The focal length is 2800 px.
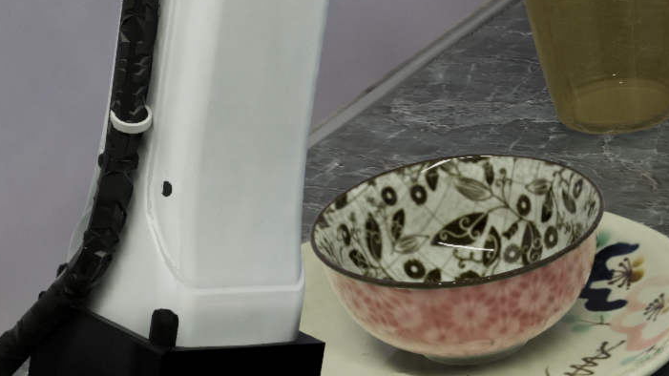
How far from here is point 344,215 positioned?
1.144 m

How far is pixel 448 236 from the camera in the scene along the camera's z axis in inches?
45.93

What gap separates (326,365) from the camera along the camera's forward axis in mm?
1133

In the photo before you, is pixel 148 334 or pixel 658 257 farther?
pixel 658 257

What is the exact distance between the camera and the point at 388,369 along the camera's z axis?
1122 millimetres

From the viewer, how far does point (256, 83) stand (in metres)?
0.832

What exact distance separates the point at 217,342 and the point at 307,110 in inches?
2.97

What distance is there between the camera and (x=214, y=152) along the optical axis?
829mm

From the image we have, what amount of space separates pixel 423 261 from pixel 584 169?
0.525 ft

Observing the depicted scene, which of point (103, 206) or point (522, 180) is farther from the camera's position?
point (522, 180)

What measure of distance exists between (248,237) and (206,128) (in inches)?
1.47

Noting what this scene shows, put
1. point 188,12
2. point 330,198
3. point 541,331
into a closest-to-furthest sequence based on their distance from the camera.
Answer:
point 188,12 < point 541,331 < point 330,198

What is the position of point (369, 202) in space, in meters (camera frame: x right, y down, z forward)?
(0.015, 0.006, 1.154)

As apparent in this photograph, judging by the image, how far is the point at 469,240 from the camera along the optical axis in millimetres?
1166

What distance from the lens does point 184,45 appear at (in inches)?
32.36

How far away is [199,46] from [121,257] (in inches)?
2.79

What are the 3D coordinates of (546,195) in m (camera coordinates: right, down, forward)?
(0.087, 0.003, 1.148)
